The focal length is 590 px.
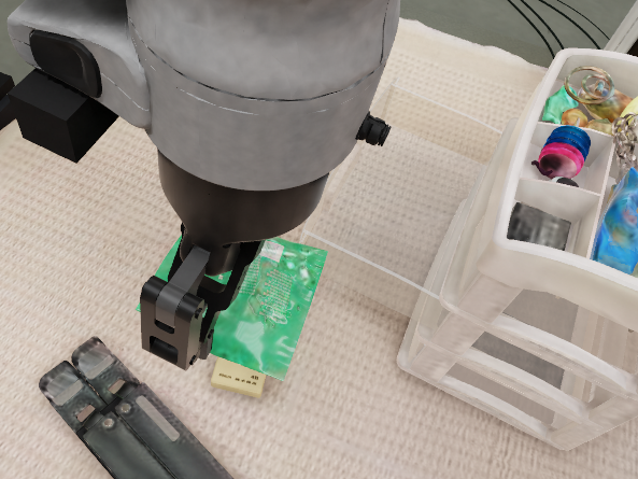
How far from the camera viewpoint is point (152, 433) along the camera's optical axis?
0.454 meters

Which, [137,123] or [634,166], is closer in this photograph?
[137,123]

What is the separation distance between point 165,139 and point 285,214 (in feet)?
0.200

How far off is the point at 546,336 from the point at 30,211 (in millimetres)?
466

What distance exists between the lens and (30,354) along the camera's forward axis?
0.489 m

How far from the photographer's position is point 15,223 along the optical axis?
552 mm

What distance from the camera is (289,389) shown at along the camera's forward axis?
0.508 meters

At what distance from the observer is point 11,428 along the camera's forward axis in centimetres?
45.8

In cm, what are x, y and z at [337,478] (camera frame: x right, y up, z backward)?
(1.4, -18.7, -47.6)

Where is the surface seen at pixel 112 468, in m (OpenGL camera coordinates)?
(-0.152, -0.168, -0.437)

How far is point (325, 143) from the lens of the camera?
0.643 ft

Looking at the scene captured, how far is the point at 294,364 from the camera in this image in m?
0.520

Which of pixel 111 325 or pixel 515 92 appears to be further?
pixel 515 92

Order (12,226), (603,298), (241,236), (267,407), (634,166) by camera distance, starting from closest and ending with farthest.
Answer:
(241,236)
(603,298)
(634,166)
(267,407)
(12,226)

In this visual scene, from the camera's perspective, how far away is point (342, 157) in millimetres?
216

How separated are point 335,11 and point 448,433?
1.420 ft

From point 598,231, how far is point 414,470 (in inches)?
9.51
